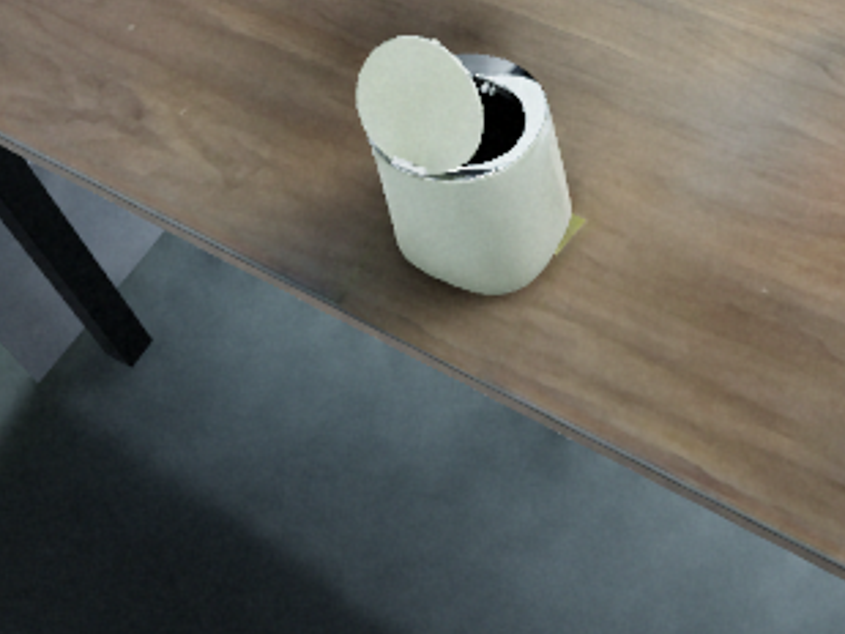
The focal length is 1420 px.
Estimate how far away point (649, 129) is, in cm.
118.4
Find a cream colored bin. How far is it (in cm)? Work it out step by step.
Location: (479, 250)
Opposite edges: (388, 200), (560, 152)
Size in the image = √((560 - 388)² + (200 - 152)²) = 179 px
True size ≈ 13.3 cm
Depth = focal length · true size / size in the image = 1420 · 13.3 / 179 = 105.5 cm
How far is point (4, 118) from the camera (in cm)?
127.2
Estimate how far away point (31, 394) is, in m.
1.98
